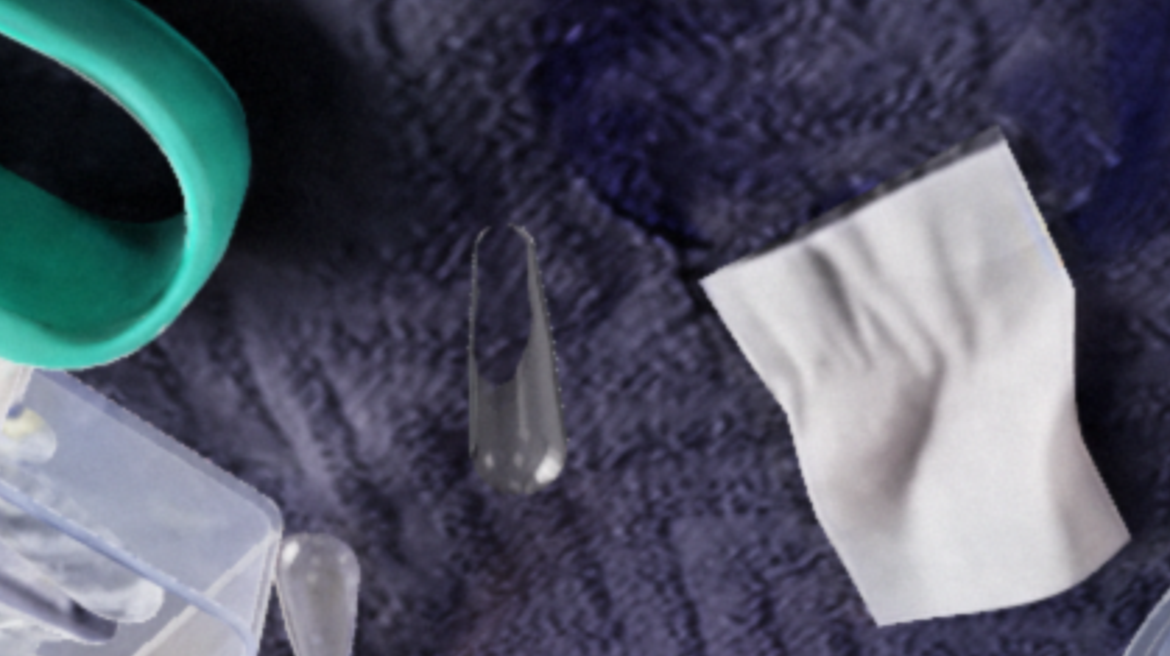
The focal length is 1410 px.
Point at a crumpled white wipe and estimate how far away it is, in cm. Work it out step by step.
Location: (925, 350)
Edge pixels: (801, 470), (1072, 335)
Span in the image = √((1072 - 801)² + (470 - 335)²) = 303 px
Physical span ≈ 3.5 cm
Depth = focal length · physical span / span in the image = 1410 · 3.5 / 303 = 16.3 cm
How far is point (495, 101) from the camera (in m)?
0.14
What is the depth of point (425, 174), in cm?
13.8
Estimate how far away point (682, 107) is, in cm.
14.1
